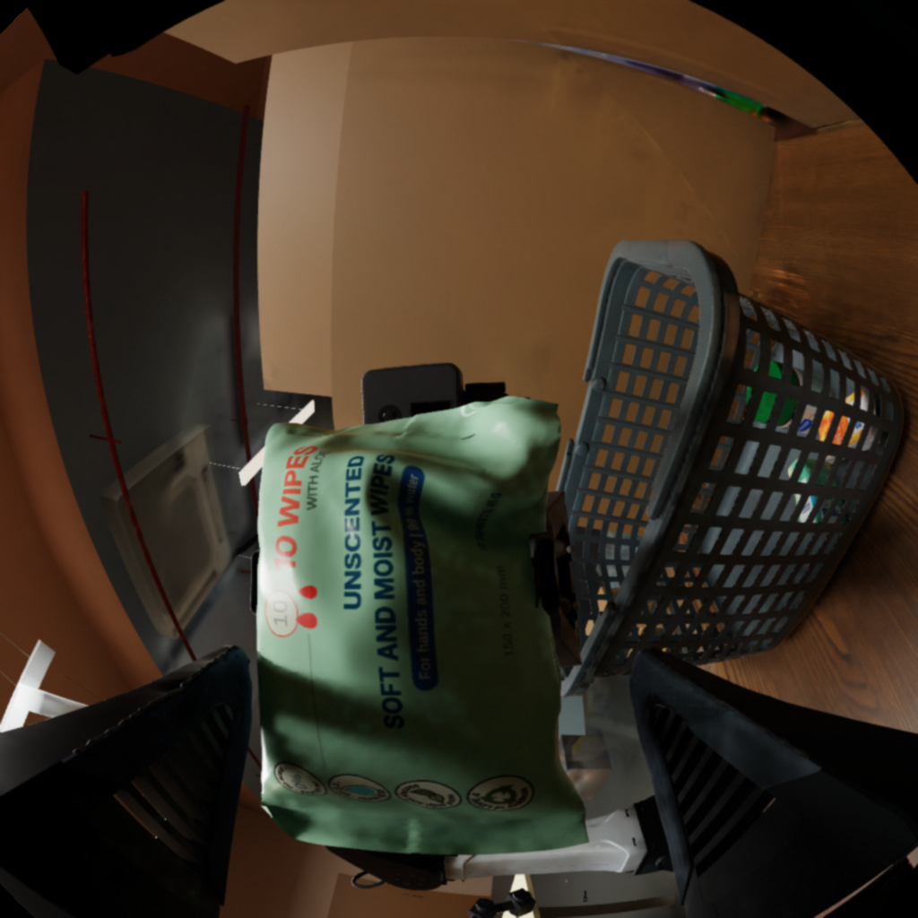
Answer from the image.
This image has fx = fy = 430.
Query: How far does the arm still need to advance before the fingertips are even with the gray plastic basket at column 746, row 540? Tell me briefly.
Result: Something like 178mm.
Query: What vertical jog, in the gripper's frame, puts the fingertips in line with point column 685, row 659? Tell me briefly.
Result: It's 218mm down.
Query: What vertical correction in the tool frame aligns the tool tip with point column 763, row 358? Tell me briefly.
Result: That's 75mm up, gripper frame.
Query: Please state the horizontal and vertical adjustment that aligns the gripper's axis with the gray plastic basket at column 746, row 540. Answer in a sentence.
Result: It's 233mm to the right and 65mm down in the gripper's frame.
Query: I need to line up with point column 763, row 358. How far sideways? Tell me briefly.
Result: 198mm to the right, more or less.
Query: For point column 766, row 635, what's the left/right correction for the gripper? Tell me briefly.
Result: That's 332mm to the right.
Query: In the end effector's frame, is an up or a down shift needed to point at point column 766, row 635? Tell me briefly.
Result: Go down.
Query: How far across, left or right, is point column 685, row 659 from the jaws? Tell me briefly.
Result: 235mm to the right, roughly.
